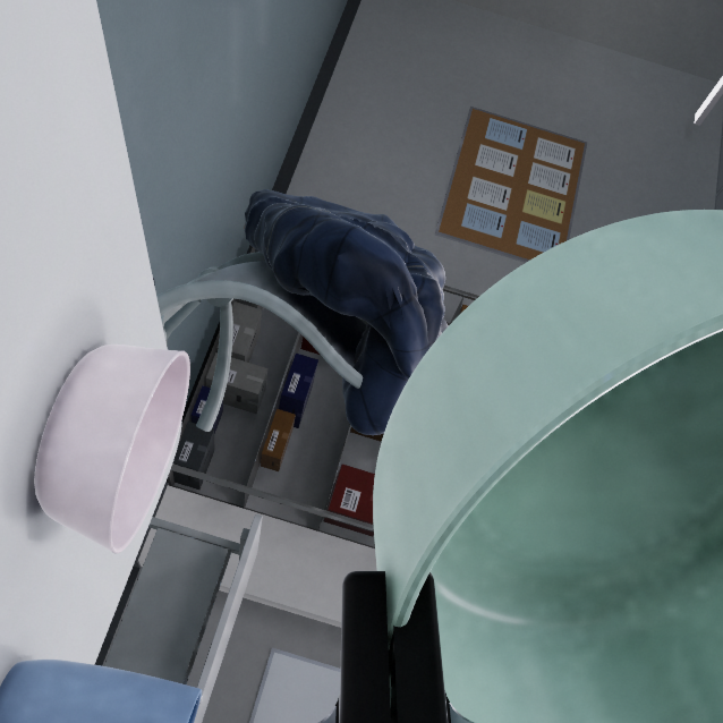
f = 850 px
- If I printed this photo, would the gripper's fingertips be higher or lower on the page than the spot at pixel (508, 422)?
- In the photo, the gripper's fingertips appear lower than the spot at pixel (508, 422).
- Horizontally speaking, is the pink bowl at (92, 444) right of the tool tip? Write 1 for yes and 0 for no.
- 0
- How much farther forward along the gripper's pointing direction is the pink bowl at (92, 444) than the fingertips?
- 23.0cm from the fingertips.
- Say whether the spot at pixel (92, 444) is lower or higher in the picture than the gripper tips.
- The spot at pixel (92, 444) is higher in the picture.
